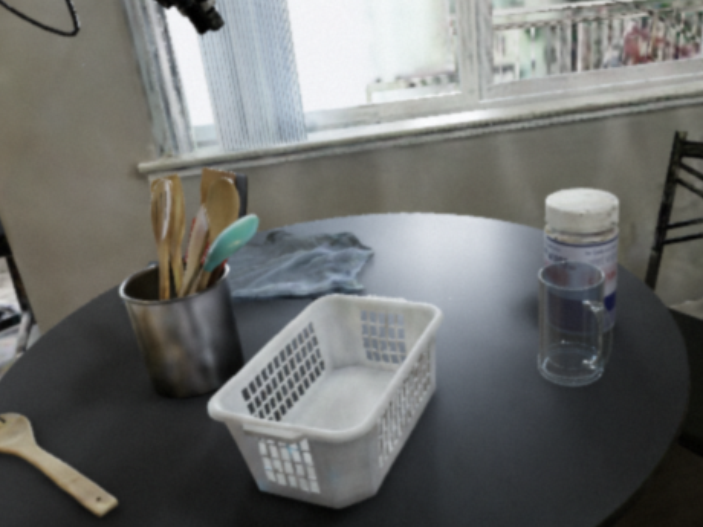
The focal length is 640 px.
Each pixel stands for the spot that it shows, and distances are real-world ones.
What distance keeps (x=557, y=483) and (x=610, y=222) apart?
38.0 cm

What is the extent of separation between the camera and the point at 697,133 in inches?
78.02

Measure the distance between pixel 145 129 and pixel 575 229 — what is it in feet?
3.872

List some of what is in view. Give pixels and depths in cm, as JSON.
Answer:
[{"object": "clear glass mug", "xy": [584, 339], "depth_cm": 82.4}, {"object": "white basket", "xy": [359, 399], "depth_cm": 89.5}, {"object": "wooden fork", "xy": [5, 436], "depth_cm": 93.3}]

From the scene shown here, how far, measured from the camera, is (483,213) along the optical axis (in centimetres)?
194.6

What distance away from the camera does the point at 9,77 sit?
1.580 metres

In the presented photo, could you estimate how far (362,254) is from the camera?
1.325 m

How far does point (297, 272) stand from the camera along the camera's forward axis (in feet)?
4.202

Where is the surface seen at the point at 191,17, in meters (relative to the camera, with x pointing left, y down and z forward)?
(0.200, -0.314, 0.837)

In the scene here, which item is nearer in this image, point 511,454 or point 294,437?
point 294,437

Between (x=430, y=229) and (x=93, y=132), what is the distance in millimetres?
868

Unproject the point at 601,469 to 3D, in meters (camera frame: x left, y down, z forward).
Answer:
(-0.285, 0.235, 0.712)

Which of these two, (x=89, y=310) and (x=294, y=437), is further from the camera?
(x=89, y=310)

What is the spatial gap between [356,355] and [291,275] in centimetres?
34.9

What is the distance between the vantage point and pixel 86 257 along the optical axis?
1.778 m

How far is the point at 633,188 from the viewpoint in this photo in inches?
79.36

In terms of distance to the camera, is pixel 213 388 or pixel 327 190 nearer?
pixel 213 388

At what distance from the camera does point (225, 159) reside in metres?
1.717
